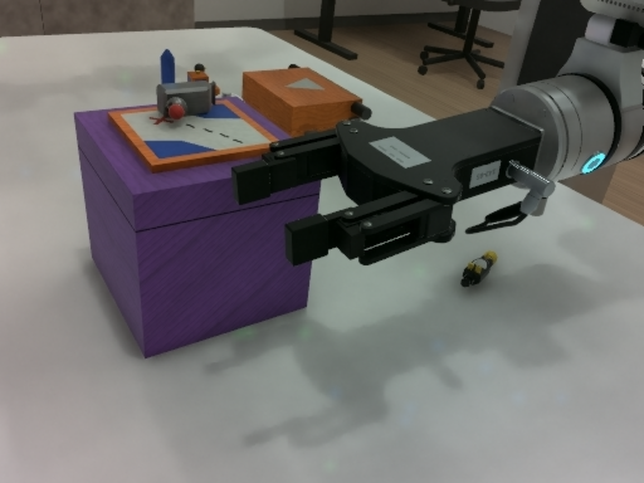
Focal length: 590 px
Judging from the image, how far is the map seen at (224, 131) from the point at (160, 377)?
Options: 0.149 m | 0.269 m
0.149 m
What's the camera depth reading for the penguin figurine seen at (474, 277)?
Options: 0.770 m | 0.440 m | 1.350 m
0.440 m
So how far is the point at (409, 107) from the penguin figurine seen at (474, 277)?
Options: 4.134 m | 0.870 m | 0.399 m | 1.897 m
0.399 m
